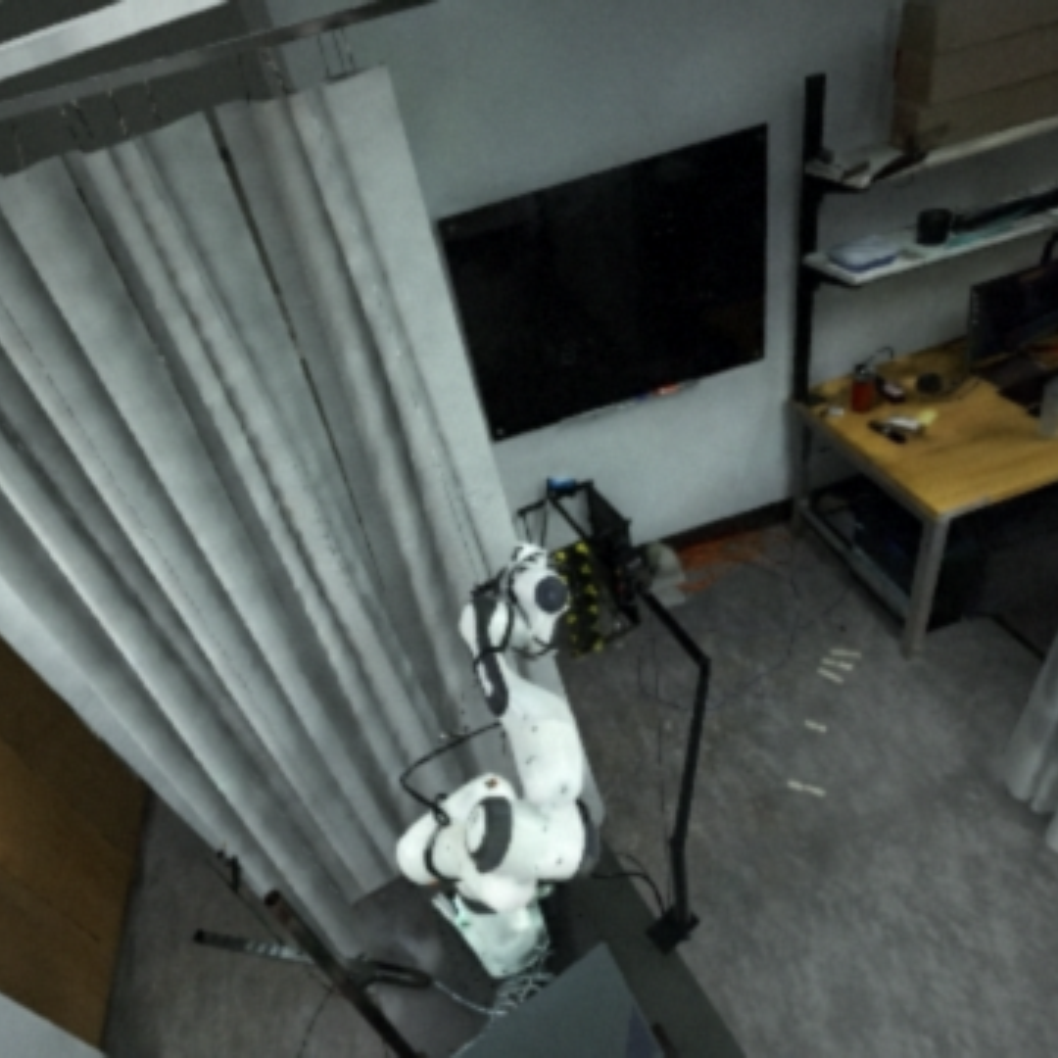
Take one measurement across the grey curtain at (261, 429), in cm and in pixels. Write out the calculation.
Physical size ≈ 99.1 cm
Endpoints: (34, 617), (443, 279)
Size in the image = √((443 - 34)² + (617 - 279)²) = 531 px
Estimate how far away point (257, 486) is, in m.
1.43
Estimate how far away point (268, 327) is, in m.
1.42
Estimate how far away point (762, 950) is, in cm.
230.2
